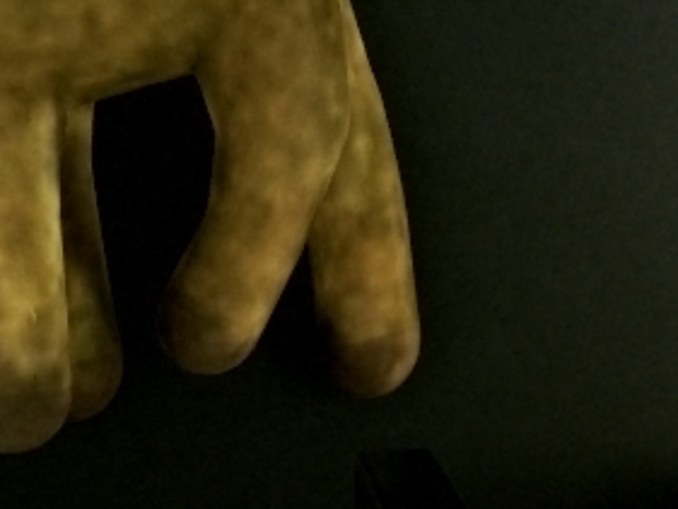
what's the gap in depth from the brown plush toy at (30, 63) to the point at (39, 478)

Seen from the camera, the point at (39, 478) lies further off than the brown plush toy at (30, 63) by about 6.9 cm.

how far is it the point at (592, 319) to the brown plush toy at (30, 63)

Going straight from the point at (592, 319) to the brown plush toy at (30, 63) covers 14.9 cm.

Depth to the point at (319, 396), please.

Along the camera's viewing axis, the point at (319, 396) is 37.0 cm out.

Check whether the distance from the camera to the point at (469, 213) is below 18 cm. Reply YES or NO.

NO

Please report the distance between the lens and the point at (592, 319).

The z-distance from the camera to the point at (592, 319) is 36.8 cm.

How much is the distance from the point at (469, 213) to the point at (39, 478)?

The vector from the point at (469, 213) to the point at (39, 478) has a length of 12.5 cm.

